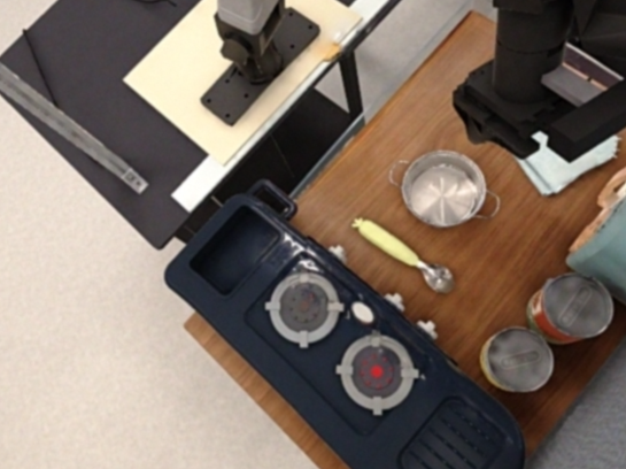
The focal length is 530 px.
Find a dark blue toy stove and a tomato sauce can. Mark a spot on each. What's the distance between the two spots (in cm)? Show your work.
Dark blue toy stove: at (399, 394), depth ≈ 57.7 cm
Tomato sauce can: at (582, 297), depth ≈ 54.5 cm
Gap in the image plane ≈ 21.4 cm
Depth gap = 57.7 - 54.5 = 3.2 cm
Distance = sqrt(gap in the image plane^2 + depth gap^2) = sqrt(21.4^2 + 3.2^2) = 21.6 cm
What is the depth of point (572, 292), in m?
0.548
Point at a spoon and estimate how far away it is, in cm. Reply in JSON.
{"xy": [435, 276], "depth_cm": 63.9}
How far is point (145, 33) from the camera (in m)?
0.854
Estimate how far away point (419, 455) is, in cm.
56.2
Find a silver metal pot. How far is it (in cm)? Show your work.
Pixel: (439, 191)
Edges: (404, 198), (484, 179)
Size in the image = sqrt((484 - 404)^2 + (198 - 179)^2) = 82 px
Real size ≈ 9.9 cm
Distance = focal length * real size / size in the image = 530 * 9.9 / 82 = 64.0 cm
